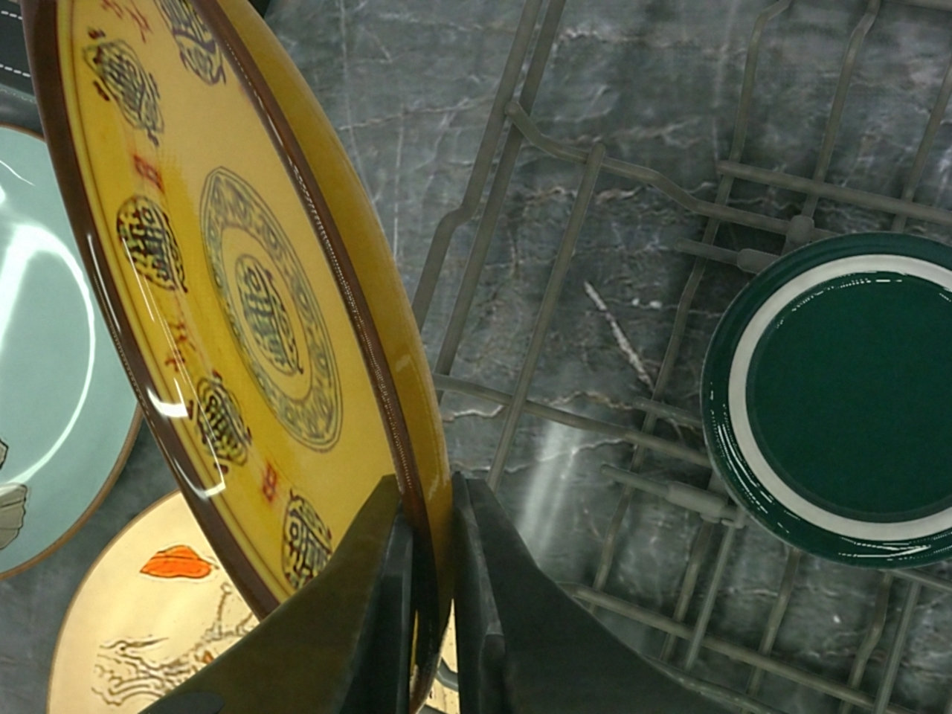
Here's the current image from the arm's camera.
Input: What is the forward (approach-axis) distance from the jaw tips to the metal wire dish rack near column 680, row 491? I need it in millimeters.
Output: about 97 millimeters
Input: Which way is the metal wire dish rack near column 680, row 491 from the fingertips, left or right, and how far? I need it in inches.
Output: right 3.0 inches
